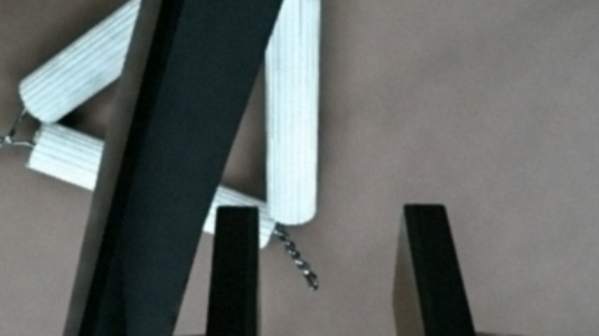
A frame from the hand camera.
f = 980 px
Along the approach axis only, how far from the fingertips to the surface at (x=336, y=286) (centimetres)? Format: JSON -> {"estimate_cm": 5.4}
